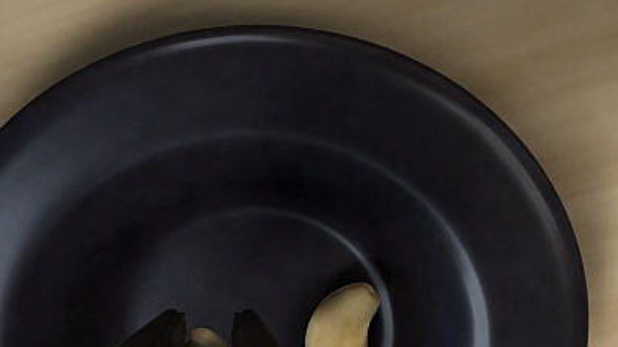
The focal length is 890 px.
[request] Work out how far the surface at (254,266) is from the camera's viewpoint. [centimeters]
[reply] ~15.1cm
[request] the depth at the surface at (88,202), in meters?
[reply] ~0.135m
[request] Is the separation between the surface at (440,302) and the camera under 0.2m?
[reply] yep
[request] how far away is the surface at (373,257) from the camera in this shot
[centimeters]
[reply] ~15.1cm
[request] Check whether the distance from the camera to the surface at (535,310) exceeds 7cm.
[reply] yep
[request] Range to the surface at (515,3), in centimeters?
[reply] ~14.7cm
